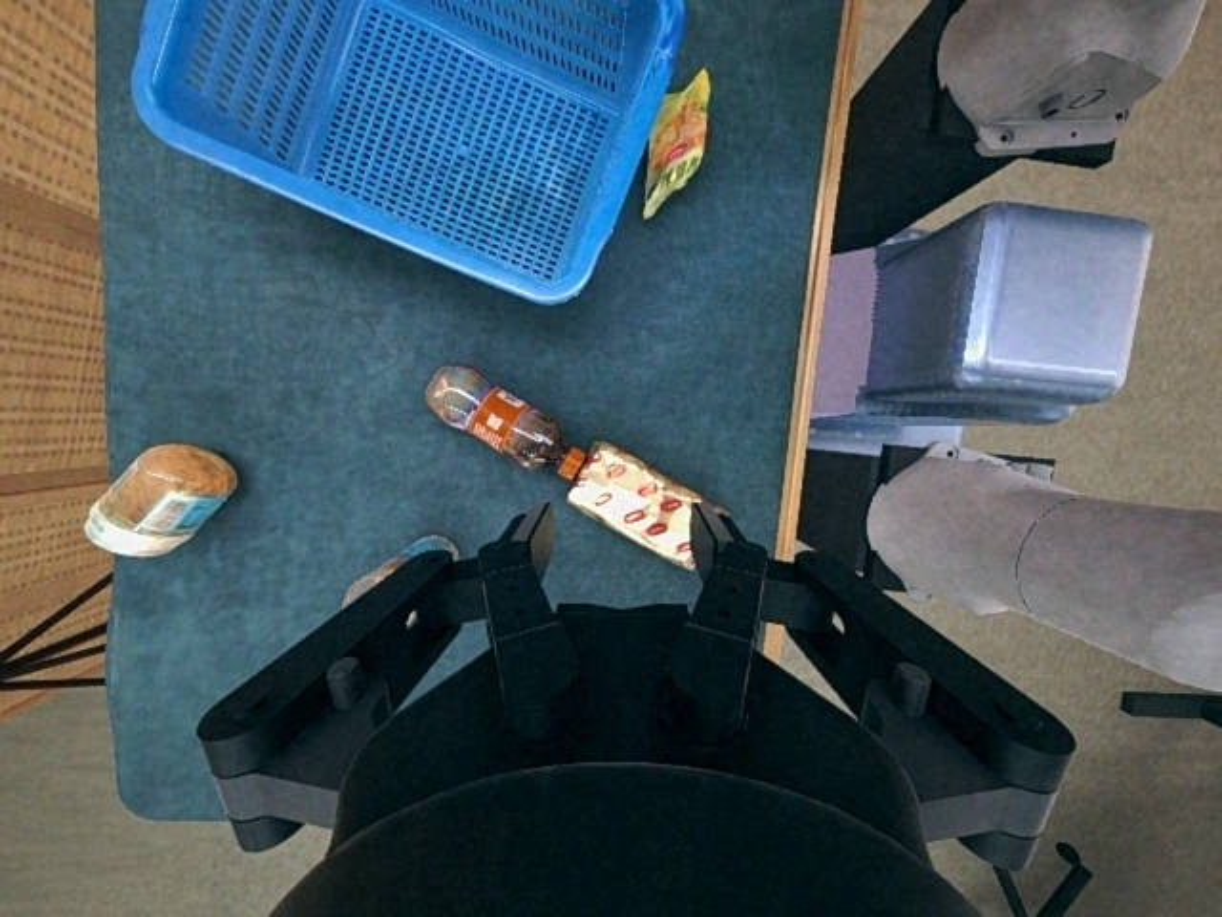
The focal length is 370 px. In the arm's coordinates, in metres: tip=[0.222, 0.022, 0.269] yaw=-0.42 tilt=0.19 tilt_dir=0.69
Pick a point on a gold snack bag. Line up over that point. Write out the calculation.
Gold snack bag: at (665, 505)
Going straight down, the gripper lands at: (601, 465)
Gap right in the picture ≈ 0.067 m
Gap up in the picture ≈ -0.041 m
Picture right, in the arm's axes = (cos(yaw), sin(yaw)) = (cos(-0.42), sin(-0.42)) = (0.913, -0.408)
Picture up, in the arm's axes = (-sin(yaw), cos(yaw)) = (0.408, 0.913)
Move = gap right × picture right + gap up × picture up = 0.067 × (0.913, -0.408) + (-0.041) × (0.408, 0.913) = (0.044, -0.065) m
Goal = tip + move = (0.222, 0.022) + (0.044, -0.065) = (0.266, -0.043) m
Length of the move = √(0.044² + (-0.065)²) = 0.078 m
Lined up to begin with (within 0.02 m)? 0.078 ≥ 0.02, so no
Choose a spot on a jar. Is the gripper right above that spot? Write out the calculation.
Jar: at (188, 480)
Going straight down, the gripper lands at: (601, 465)
Gap right in the picture ≈ -0.374 m
Gap up in the picture ≈ -0.006 m
Picture right, in the arm's axes = (cos(yaw), sin(yaw)) = (cos(-0.42), sin(-0.42)) = (0.913, -0.408)
Picture up, in the arm's axes = (-sin(yaw), cos(yaw)) = (0.408, 0.913)
Move = gap right × picture right + gap up × picture up = -0.374 × (0.913, -0.408) + (-0.006) × (0.408, 0.913) = (-0.344, 0.147) m
Goal = tip + move = (0.222, 0.022) + (-0.344, 0.147) = (-0.122, 0.169) m
Length of the move = √((-0.344)² + 0.147²) = 0.374 m
Lined up (within 0.02 m)? 0.374 ≥ 0.02, so no
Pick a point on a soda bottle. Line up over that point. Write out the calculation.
Soda bottle: at (505, 430)
Going straight down, the gripper lands at: (601, 465)
Gap right in the picture ≈ -0.091 m
Gap up in the picture ≈ 0.037 m
Picture right, in the arm's axes = (cos(yaw), sin(yaw)) = (cos(-0.42), sin(-0.42)) = (0.913, -0.408)
Picture up, in the arm's axes = (-sin(yaw), cos(yaw)) = (0.408, 0.913)
Move = gap right × picture right + gap up × picture up = -0.091 × (0.913, -0.408) + 0.037 × (0.408, 0.913) = (-0.068, 0.071) m
Goal = tip + move = (0.222, 0.022) + (-0.068, 0.071) = (0.154, 0.093) m
Length of the move = √((-0.068)² + 0.071²) = 0.098 m
Lined up to begin with (within 0.02 m)? 0.098 ≥ 0.02, so no
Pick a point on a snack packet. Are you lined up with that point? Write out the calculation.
Snack packet: at (671, 169)
Going straight down, the gripper lands at: (601, 465)
Gap right in the picture ≈ 0.066 m
Gap up in the picture ≈ 0.280 m
Picture right, in the arm's axes = (cos(yaw), sin(yaw)) = (cos(-0.42), sin(-0.42)) = (0.913, -0.408)
Picture up, in the arm's axes = (-sin(yaw), cos(yaw)) = (0.408, 0.913)
Move = gap right × picture right + gap up × picture up = 0.066 × (0.913, -0.408) + 0.280 × (0.408, 0.913) = (0.174, 0.229) m
Goal = tip + move = (0.222, 0.022) + (0.174, 0.229) = (0.396, 0.251) m
Length of the move = √(0.174² + 0.229²) = 0.288 m
Lined up (within 0.02 m)? 0.288 ≥ 0.02, so no
